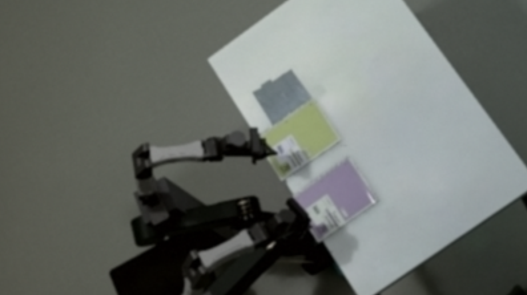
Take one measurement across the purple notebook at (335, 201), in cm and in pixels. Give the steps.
Real span ≈ 20.8 cm
Opposite edges: (317, 176), (349, 221)
Span in pixels = √((349 - 317)² + (221 - 176)²) = 55 px
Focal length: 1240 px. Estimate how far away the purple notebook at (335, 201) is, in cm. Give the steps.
Distance = focal length · real span / span in pixels = 1240 · 20.8 / 55 = 468.9 cm
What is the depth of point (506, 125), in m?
5.04
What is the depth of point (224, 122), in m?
5.49
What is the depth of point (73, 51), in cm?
586.8
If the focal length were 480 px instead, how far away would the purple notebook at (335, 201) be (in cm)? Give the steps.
Distance = focal length · real span / span in pixels = 480 · 20.8 / 55 = 181.5 cm
